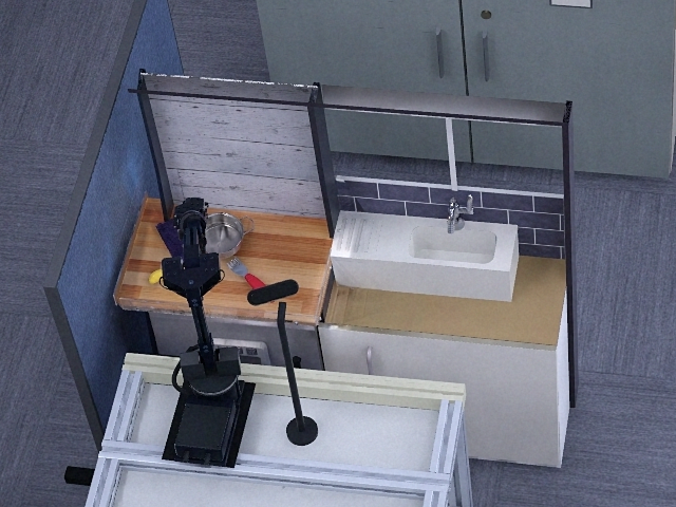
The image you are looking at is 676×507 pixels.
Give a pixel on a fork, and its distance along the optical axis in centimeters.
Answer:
(243, 270), 452.3 centimeters

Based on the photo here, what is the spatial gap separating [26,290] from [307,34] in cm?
87.8

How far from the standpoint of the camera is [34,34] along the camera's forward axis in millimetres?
5703

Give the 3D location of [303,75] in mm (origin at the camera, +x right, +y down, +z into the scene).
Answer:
(-77, -397, 5127)

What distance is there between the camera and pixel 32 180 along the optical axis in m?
5.419

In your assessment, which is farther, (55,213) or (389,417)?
(55,213)

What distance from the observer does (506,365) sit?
177.60 inches

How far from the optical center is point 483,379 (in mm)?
4566

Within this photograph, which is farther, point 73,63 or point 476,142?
point 73,63

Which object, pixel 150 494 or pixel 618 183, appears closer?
pixel 150 494

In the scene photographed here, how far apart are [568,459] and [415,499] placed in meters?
0.687

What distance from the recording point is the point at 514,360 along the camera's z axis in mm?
4491

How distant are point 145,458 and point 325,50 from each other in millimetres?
1171

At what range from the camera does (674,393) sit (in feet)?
16.045

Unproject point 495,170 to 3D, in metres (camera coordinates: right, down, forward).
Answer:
(0.364, -0.191, 5.303)

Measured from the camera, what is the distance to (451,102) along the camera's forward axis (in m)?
4.245

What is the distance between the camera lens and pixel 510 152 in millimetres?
5212

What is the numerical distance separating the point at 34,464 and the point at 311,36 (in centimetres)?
110.3
